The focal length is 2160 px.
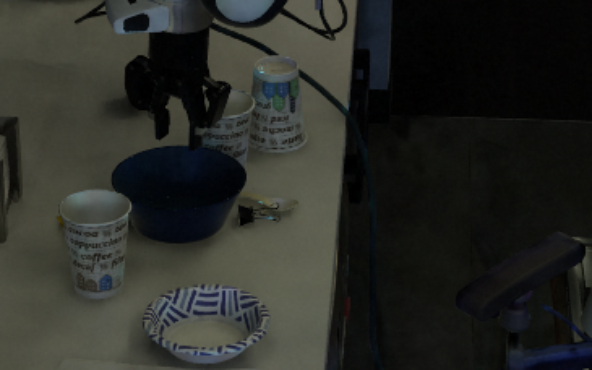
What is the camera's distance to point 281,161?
9.765 feet

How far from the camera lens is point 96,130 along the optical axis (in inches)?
120.11

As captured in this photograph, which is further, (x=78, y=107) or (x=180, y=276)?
(x=78, y=107)

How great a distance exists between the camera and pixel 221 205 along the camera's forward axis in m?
2.741

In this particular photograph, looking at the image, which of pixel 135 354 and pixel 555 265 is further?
pixel 135 354

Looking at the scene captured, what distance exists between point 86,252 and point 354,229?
6.405 feet

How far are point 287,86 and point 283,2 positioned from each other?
1.622ft

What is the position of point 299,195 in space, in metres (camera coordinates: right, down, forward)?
(0.004, 0.014, 2.893)

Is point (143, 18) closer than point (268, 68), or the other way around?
point (143, 18)

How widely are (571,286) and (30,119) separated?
809 millimetres

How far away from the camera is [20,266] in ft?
8.934

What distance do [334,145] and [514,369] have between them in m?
0.873

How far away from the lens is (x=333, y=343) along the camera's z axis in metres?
2.687

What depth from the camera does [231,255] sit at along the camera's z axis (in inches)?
108.40

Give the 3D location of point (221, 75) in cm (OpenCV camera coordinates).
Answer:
(-11.1, -16.3, 321.0)

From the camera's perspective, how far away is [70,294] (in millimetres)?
2667

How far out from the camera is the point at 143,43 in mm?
3307
